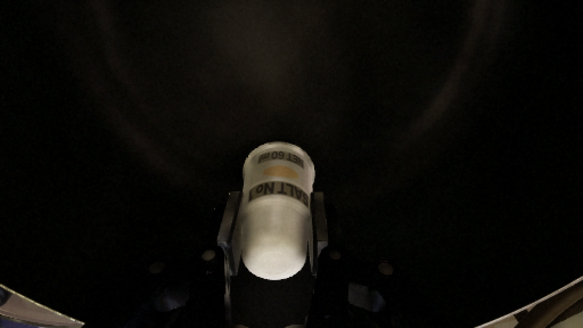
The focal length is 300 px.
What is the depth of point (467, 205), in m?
0.153
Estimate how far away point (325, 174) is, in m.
0.205
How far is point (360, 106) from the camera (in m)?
0.179
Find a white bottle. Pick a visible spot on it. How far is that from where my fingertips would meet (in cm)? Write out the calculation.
Where the fingertips would meet: at (277, 202), depth ~ 16.2 cm
White bottle: at (276, 208), depth ~ 13.5 cm
Ahead = object depth - fingertip depth = 13.5 - 16.2 = -2.7 cm
Right of the fingertips ~ 0.1 cm
Down from the fingertips ~ -0.1 cm
Straight-line distance = sqrt(ahead**2 + right**2 + down**2) = sqrt((-2.7)**2 + 0.1**2 + (-0.1)**2) = 2.7 cm
